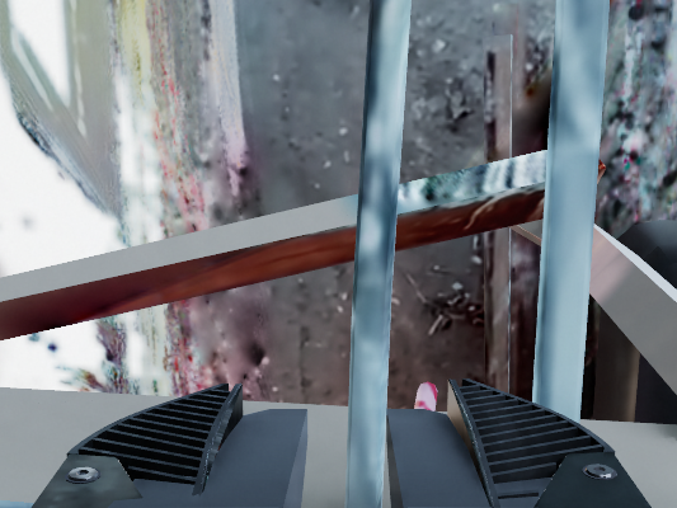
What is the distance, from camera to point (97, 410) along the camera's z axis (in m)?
0.30

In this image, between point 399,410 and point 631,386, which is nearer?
point 399,410

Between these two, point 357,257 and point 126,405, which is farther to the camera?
point 126,405

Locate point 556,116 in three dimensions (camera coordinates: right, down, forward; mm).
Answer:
(50, -32, 189)

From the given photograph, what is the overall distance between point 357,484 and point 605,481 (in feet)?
0.31

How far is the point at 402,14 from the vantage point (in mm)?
192

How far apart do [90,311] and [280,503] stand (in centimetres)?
25.4

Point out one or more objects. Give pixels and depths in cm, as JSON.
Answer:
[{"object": "grey rod", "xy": [379, 229], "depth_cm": 20.2}, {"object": "drying rack", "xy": [130, 276], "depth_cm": 35.2}]

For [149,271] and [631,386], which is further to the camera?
[631,386]

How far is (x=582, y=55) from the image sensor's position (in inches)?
7.30

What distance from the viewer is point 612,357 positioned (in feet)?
2.24

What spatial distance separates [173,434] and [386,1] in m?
0.11

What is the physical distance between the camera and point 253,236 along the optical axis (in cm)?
37.9

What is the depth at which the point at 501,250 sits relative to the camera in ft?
2.69

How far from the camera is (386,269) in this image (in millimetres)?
204

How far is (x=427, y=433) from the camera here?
168mm

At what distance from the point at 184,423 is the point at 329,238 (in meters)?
0.24

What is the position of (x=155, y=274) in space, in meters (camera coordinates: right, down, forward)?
(-0.079, 0.009, 0.360)
